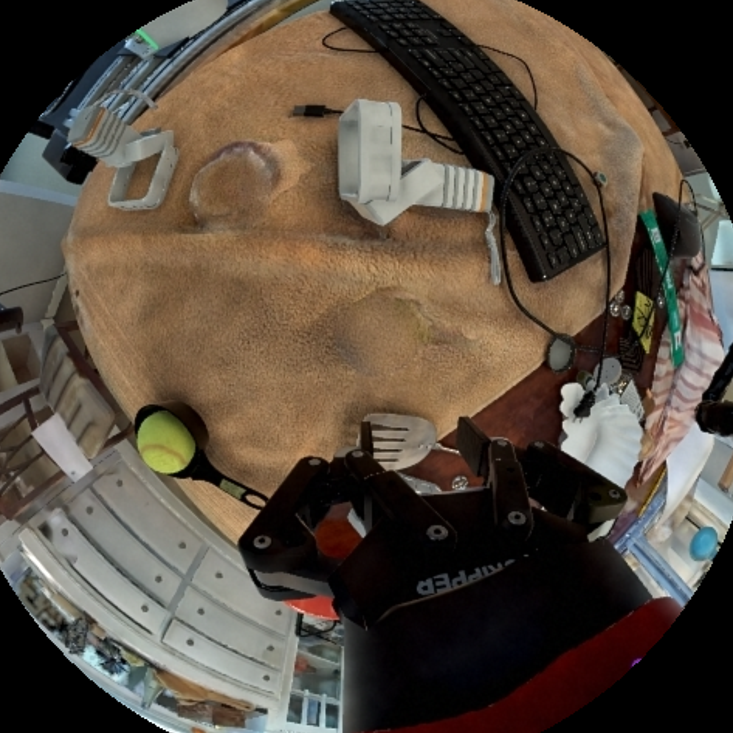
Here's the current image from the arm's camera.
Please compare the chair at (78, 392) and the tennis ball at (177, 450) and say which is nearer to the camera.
tennis ball

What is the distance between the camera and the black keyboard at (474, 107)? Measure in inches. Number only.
6.9

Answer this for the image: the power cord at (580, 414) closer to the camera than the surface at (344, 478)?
No.

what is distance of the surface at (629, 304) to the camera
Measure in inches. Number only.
9.9

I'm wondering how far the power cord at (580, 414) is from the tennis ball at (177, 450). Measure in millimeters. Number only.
432

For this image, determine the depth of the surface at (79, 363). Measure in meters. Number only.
0.610

